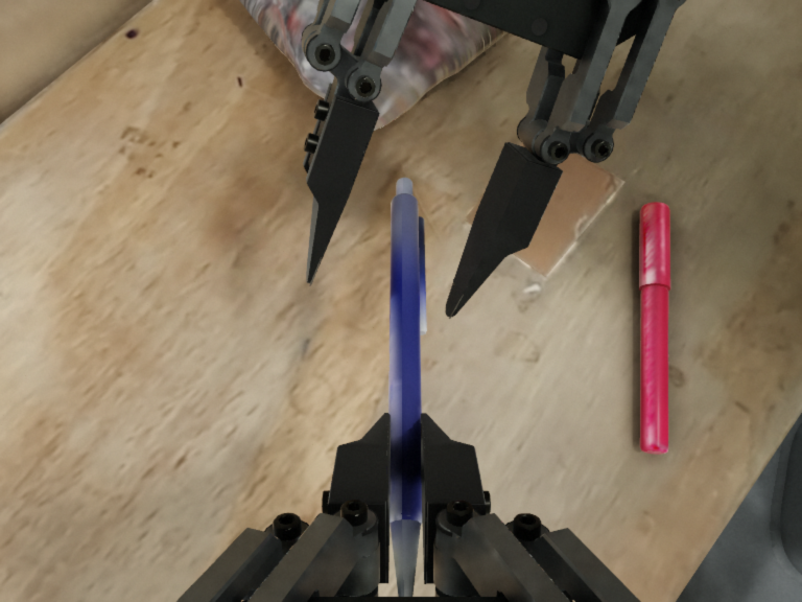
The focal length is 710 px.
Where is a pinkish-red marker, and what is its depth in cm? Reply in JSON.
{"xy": [649, 331], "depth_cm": 37.1}
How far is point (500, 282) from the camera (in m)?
0.40
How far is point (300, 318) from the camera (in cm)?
38.8
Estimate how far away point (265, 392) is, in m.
0.37
